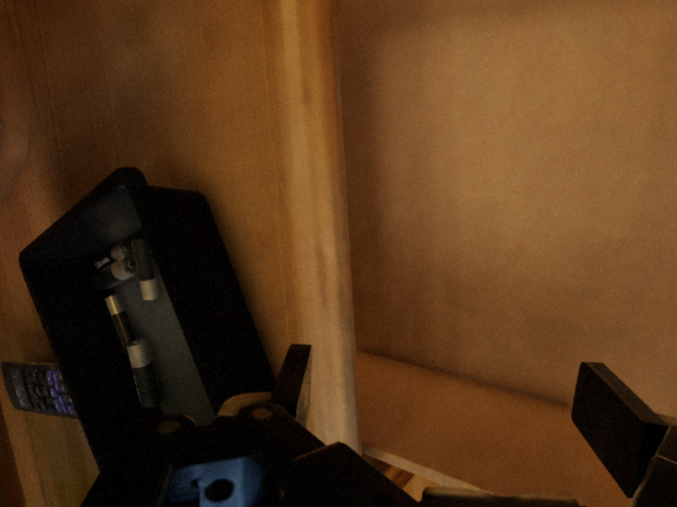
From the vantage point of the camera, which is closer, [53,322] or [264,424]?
[264,424]

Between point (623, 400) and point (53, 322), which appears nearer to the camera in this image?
point (623, 400)

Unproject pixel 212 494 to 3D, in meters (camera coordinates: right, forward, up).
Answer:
(-0.026, 0.107, -0.051)

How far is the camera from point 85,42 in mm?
335

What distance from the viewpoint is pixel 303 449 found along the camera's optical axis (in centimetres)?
9.9

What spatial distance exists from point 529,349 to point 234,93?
10.70 inches

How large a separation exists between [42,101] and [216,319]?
252 millimetres

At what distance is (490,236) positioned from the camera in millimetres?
362

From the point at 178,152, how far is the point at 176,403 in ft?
0.596

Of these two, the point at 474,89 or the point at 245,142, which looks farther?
the point at 474,89

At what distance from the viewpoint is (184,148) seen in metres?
0.296

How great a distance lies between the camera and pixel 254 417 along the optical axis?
0.109m

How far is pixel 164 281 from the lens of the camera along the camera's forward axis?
248 millimetres

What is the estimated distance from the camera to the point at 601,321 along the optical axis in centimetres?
32.6

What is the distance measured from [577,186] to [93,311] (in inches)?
13.88

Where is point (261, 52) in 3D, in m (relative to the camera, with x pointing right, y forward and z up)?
(-0.037, 0.241, 0.097)

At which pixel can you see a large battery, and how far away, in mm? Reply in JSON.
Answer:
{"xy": [107, 278], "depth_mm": 357}

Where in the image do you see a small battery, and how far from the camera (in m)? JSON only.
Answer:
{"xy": [123, 330], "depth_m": 0.372}

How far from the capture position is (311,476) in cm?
8.6
